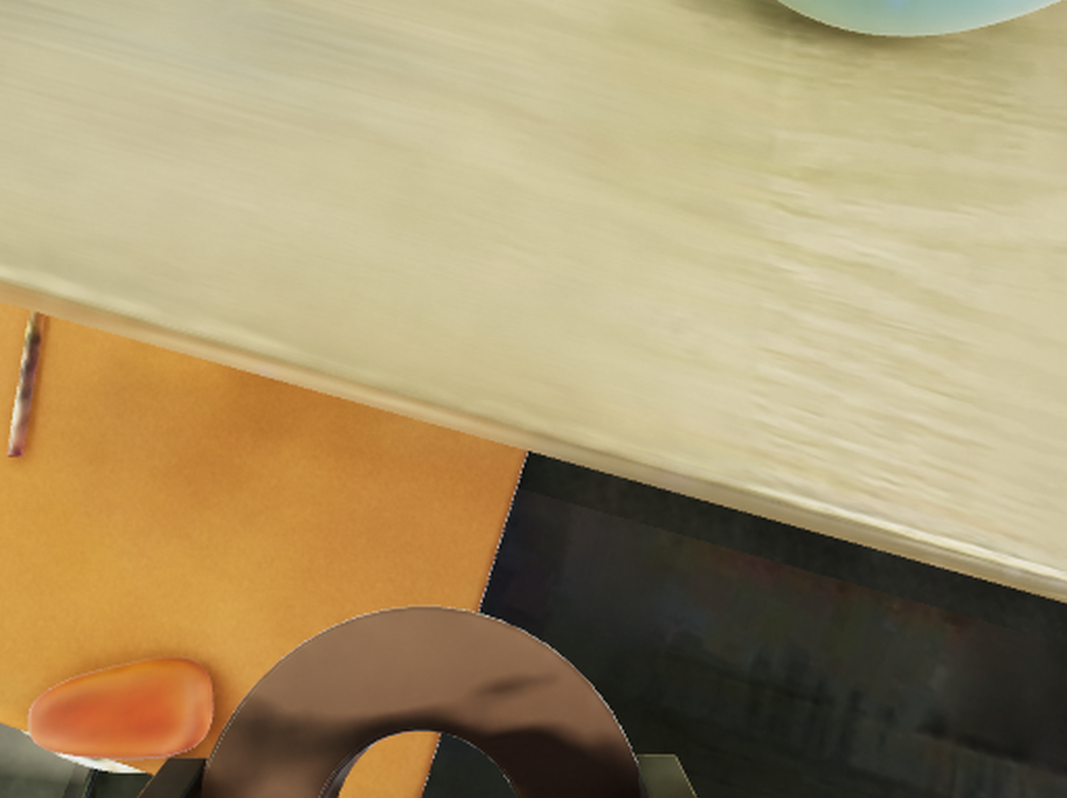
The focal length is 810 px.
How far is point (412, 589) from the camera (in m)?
0.435
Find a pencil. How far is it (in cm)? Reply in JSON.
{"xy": [17, 427], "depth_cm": 44.7}
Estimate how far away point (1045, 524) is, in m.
0.221
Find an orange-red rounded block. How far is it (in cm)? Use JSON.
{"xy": [132, 697], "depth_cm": 40.2}
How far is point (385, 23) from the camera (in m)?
0.254
